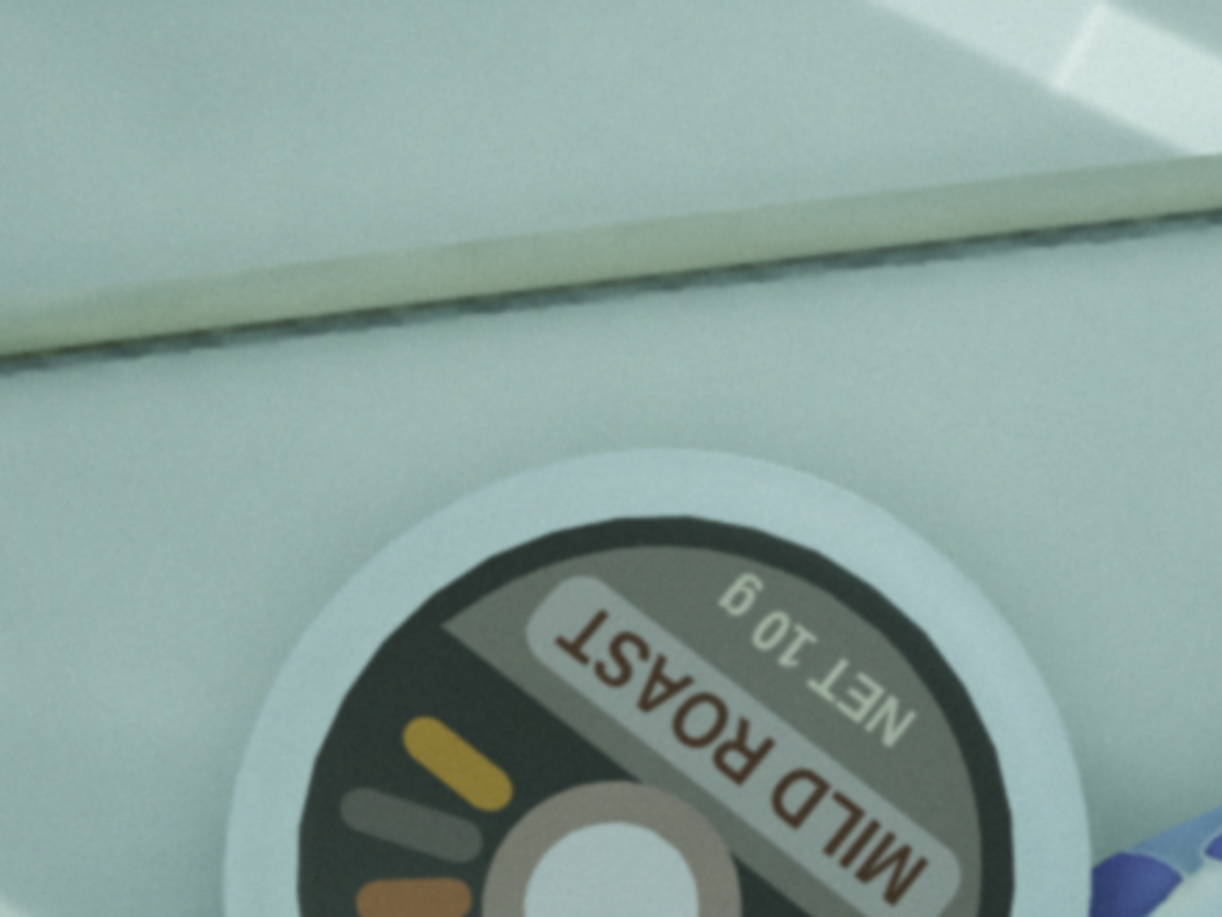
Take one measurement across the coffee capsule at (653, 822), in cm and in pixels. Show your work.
Physical size ≈ 5.1 cm
Edge pixels: (227, 822), (1086, 822)
Size in the image = 1086 - 227 = 859 px
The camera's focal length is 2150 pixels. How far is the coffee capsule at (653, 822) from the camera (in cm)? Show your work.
Distance = focal length * physical size / size in the image = 2150 * 5.1 / 859 = 12.8 cm
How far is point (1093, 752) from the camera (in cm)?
17.5
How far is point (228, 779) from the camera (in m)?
0.18
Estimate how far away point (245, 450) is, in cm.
18.3
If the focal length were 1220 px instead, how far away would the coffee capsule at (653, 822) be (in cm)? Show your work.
Distance = focal length * physical size / size in the image = 1220 * 5.1 / 859 = 7.2 cm
